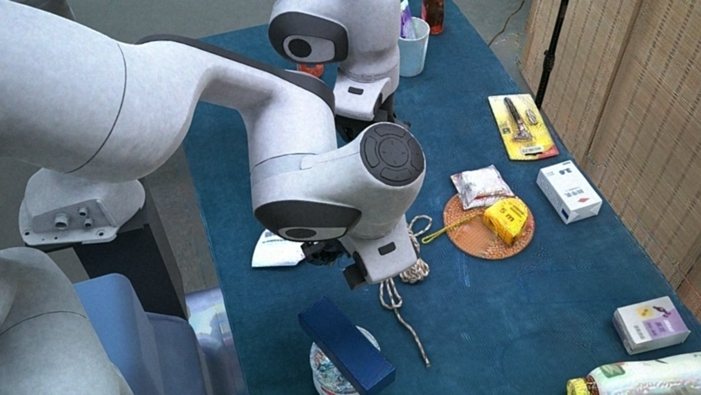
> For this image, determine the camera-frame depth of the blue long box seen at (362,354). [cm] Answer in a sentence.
The estimated depth of the blue long box seen at (362,354) from the camera is 94.3cm.
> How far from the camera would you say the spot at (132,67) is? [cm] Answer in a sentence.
The spot at (132,67) sits 50.5cm from the camera.
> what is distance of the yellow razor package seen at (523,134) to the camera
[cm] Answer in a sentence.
The depth of the yellow razor package seen at (523,134) is 133.9cm.
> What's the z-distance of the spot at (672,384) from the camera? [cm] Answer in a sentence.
Relative to the camera, the spot at (672,384) sits at a depth of 96.4cm.
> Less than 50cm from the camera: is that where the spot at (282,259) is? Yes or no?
no
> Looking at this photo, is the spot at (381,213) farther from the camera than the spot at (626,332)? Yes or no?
no
